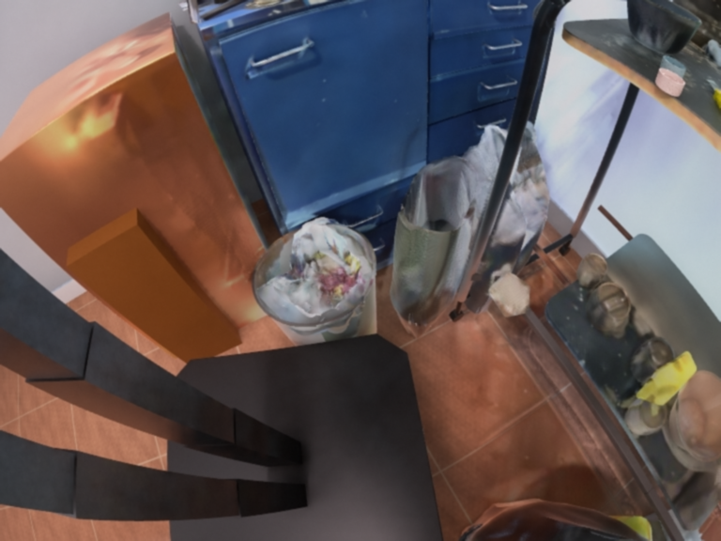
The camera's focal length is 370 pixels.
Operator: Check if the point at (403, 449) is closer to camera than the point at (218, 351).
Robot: Yep.
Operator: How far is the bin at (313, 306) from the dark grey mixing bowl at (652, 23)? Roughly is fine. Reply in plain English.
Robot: Approximately 85 cm.
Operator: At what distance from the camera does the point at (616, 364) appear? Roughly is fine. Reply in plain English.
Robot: I'd say 64 cm.
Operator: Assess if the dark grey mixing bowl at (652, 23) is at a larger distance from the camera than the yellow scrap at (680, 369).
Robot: Nope.
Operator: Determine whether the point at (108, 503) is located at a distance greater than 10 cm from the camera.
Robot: Yep.
